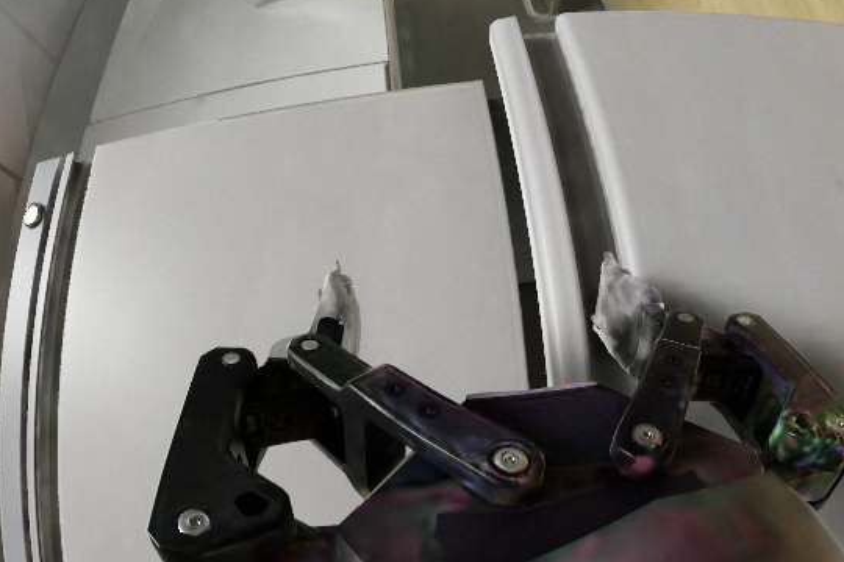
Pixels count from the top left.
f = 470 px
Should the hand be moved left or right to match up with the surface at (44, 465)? left
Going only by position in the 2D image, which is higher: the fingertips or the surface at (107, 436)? the fingertips
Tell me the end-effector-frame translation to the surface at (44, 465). left 0.251 m, down 0.151 m, forward 0.016 m
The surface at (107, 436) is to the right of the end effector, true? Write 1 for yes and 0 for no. 0
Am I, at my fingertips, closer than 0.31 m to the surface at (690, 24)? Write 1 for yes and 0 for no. 1
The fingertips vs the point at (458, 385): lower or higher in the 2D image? higher
